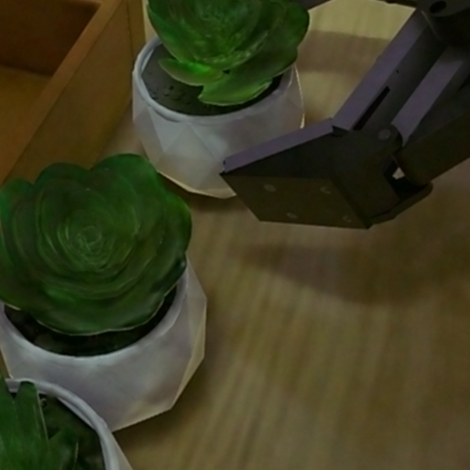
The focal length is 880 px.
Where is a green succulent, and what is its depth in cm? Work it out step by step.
Pixel: (215, 26)
Edges: (134, 67), (301, 94)
Size in pixels = √((301 - 134)² + (94 - 67)²) = 169 px
True size ≈ 6.0 cm
Distance = focal length × true size / size in pixels = 880 × 6.0 / 169 = 31.2 cm
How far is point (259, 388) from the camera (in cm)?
27.5
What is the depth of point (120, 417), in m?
0.250
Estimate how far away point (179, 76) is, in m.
0.283
